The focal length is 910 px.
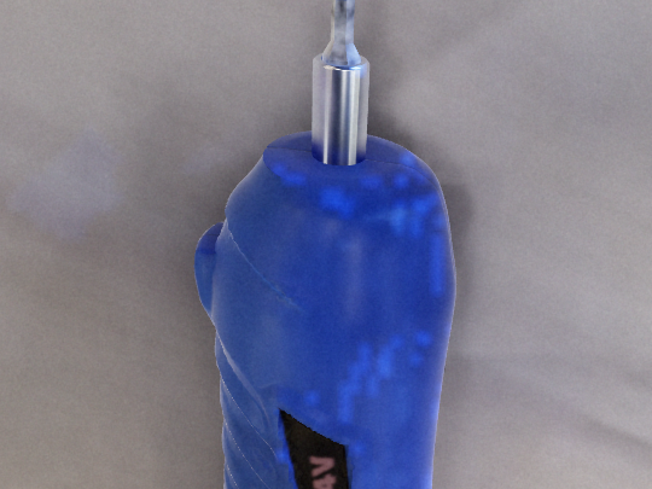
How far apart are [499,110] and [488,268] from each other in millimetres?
36

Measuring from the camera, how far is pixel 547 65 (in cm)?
18.1

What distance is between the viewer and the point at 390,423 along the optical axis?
0.560 ft

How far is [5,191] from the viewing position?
0.198 meters

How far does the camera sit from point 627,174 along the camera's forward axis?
7.49 inches

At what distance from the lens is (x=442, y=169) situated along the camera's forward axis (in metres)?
0.192

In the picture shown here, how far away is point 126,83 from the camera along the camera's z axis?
18.7 centimetres

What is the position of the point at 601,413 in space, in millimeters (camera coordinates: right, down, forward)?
(67, 41, 217)

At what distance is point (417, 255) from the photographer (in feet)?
0.517

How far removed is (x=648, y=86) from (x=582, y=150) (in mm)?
18

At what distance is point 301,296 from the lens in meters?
0.156

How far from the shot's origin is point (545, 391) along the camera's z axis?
21.5 centimetres

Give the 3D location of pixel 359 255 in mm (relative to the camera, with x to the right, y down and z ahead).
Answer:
(6, 2, 153)

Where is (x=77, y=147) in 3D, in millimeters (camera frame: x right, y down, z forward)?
(-52, -20, 193)

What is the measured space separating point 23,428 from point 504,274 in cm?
12.4

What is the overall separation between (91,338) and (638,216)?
0.416 ft
